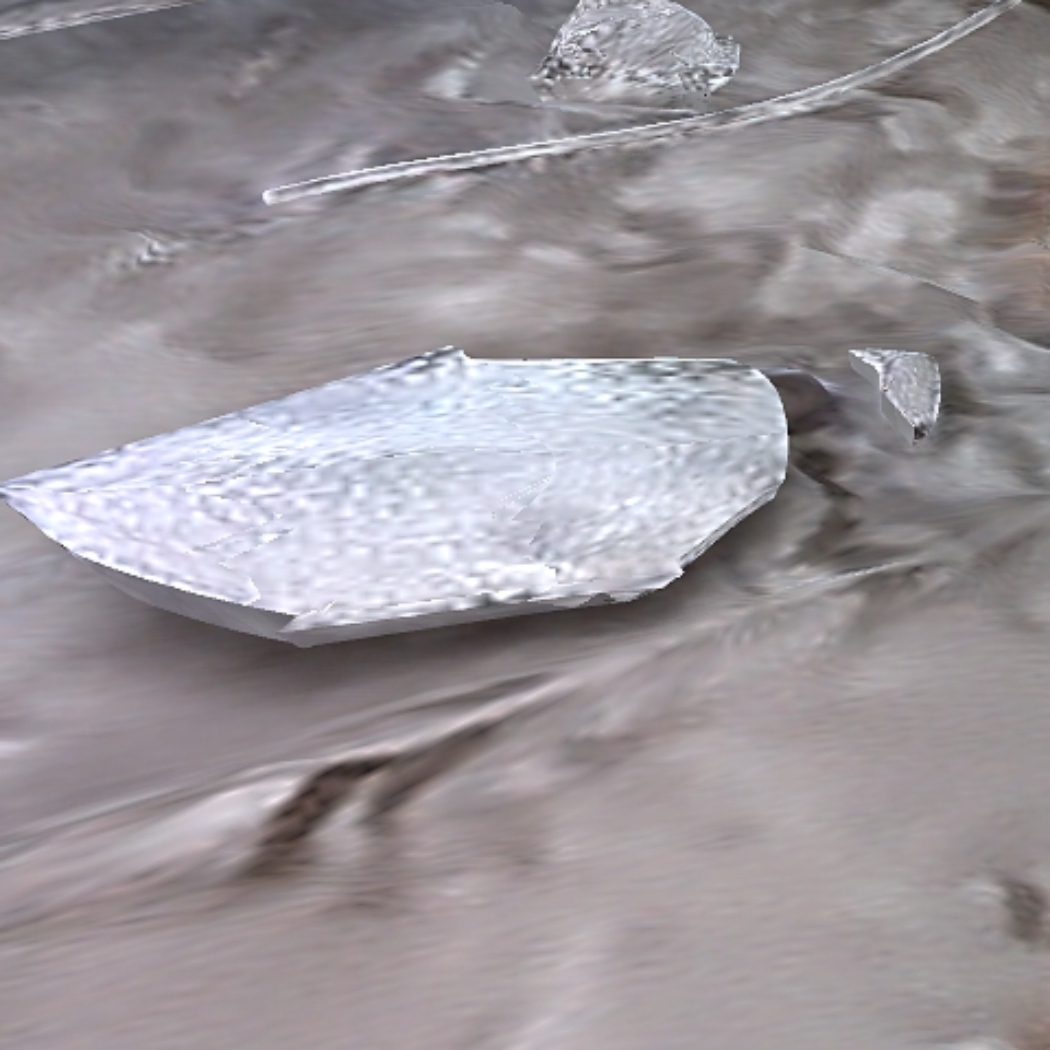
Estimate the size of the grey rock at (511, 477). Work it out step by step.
True size: about 18.2 cm
Edge pixels: (55, 542), (787, 438)
Size in the image = sqrt((787 - 55)^2 + (542 - 438)^2) = 739 px
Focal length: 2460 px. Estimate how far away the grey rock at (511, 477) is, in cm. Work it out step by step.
Distance from the camera = focal length * true size / size in the image = 2460 * 18.2 / 739 = 60.6 cm
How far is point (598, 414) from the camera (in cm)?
61.5
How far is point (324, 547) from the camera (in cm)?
59.9
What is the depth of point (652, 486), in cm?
60.6
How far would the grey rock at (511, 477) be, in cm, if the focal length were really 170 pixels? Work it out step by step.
Distance from the camera = focal length * true size / size in the image = 170 * 18.2 / 739 = 4.2 cm
